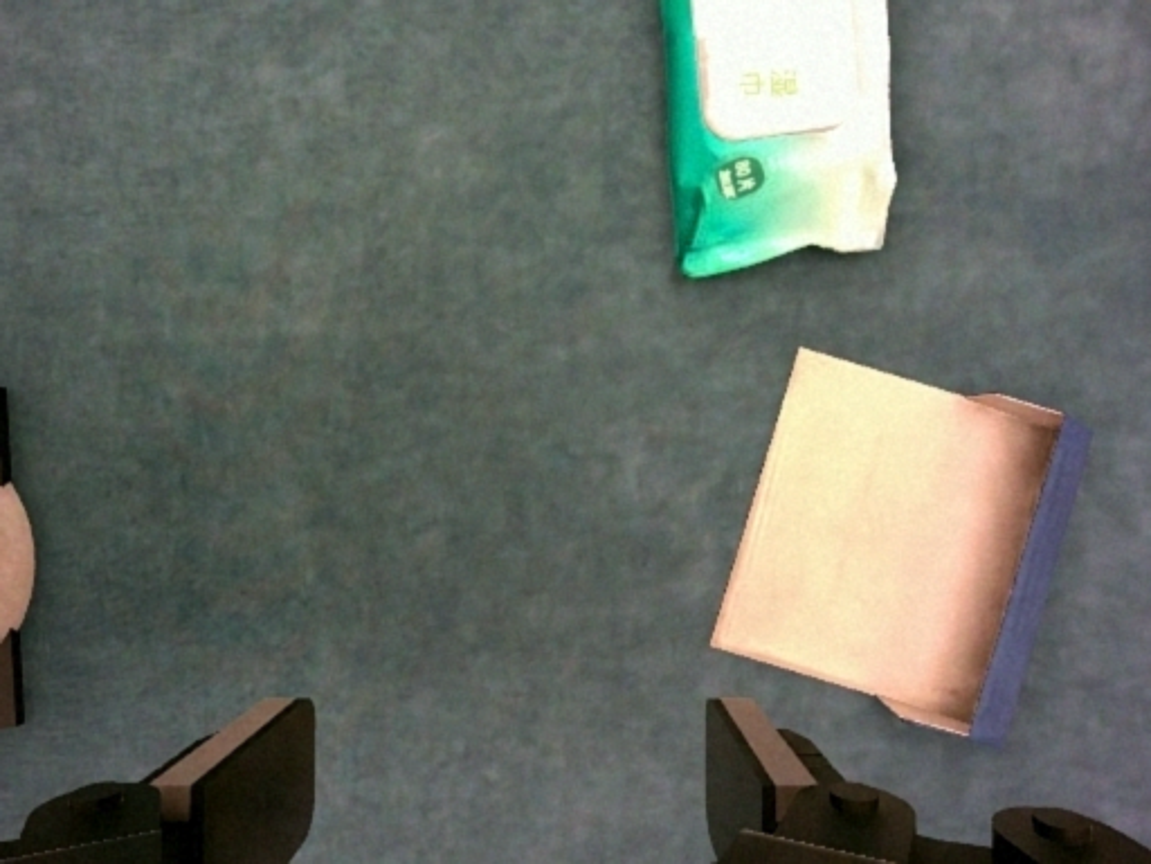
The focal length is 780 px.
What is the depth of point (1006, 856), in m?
0.075
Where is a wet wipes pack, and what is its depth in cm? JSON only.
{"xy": [801, 160], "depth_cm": 36.9}
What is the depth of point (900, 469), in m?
0.396
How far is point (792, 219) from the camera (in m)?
0.378
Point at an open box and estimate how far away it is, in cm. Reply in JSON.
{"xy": [844, 579], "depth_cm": 39.5}
